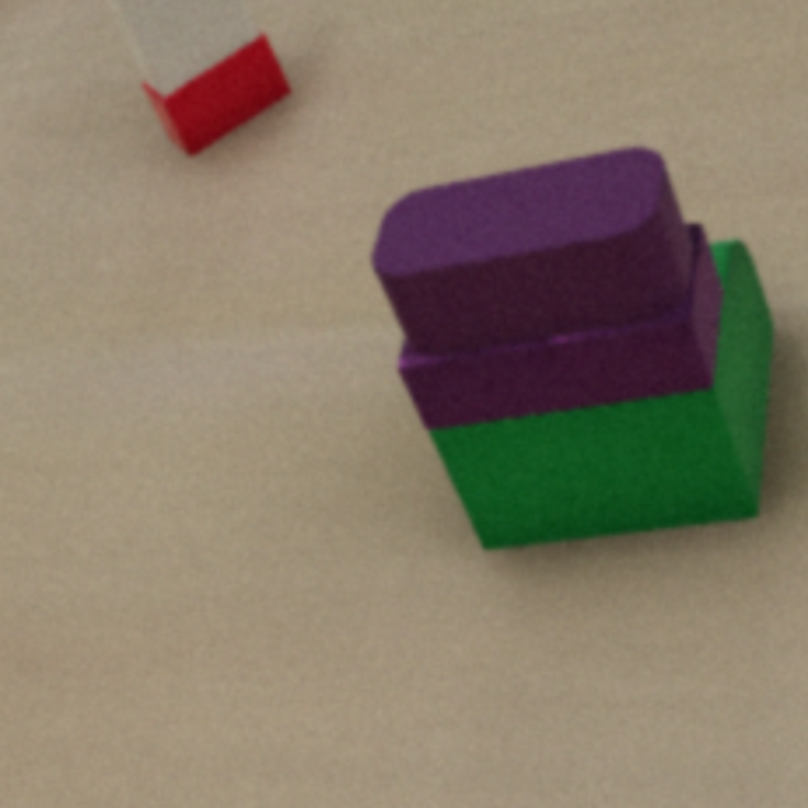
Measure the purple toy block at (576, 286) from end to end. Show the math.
Physical span ≈ 6.5 cm
Opposite edges: (399, 322), (713, 259)
Apparent span = √((713 − 399)² + (322 − 259)²) = 320 px
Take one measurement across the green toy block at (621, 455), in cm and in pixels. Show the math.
Physical span ≈ 7.9 cm
Opposite edges: (483, 549), (772, 353)
Apparent span = √((772 − 483)² + (549 − 353)²) = 349 px
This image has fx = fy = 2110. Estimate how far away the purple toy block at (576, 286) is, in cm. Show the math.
Distance from the camera = focal length × physical span ÷ apparent span = 2110 × 6.5 ÷ 320 = 42.9 cm
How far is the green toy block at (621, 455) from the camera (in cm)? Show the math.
Distance from the camera = focal length × physical span ÷ apparent span = 2110 × 7.9 ÷ 349 = 47.8 cm
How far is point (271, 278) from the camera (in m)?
0.586
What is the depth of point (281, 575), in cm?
49.4
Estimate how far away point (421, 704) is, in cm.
44.7
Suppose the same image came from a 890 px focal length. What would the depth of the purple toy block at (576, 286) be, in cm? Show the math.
Distance from the camera = focal length × physical span ÷ apparent span = 890 × 6.5 ÷ 320 = 18.1 cm
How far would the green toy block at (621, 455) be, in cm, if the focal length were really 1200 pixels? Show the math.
Distance from the camera = focal length × physical span ÷ apparent span = 1200 × 7.9 ÷ 349 = 27.2 cm
